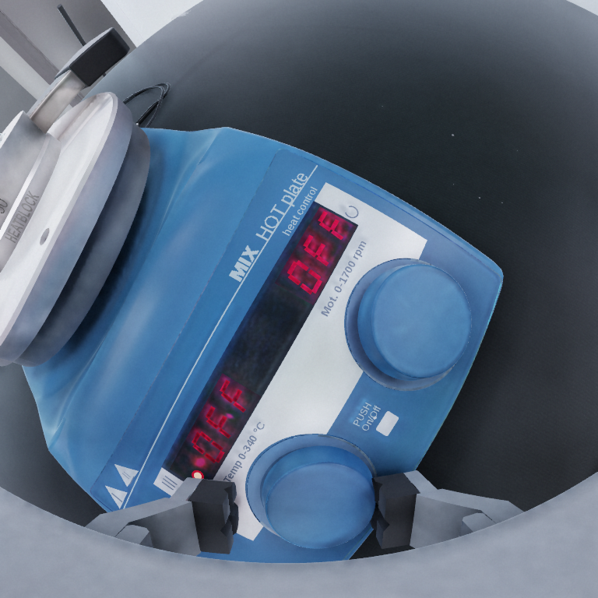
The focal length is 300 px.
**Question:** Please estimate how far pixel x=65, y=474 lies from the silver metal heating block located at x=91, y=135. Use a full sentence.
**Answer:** Pixel x=65, y=474 and the silver metal heating block located at x=91, y=135 sit about 9.1 inches from each other.

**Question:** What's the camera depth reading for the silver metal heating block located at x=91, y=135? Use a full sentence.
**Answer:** The range from the camera to the silver metal heating block located at x=91, y=135 is 3.2 inches.

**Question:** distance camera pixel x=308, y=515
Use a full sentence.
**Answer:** Relative to the camera, pixel x=308, y=515 sits at a depth of 2.7 inches.

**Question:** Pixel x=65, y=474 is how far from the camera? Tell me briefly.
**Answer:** The depth at pixel x=65, y=474 is 5.9 inches.

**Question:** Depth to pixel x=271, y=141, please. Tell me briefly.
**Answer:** In camera coordinates, pixel x=271, y=141 has a depth of 3.9 inches.

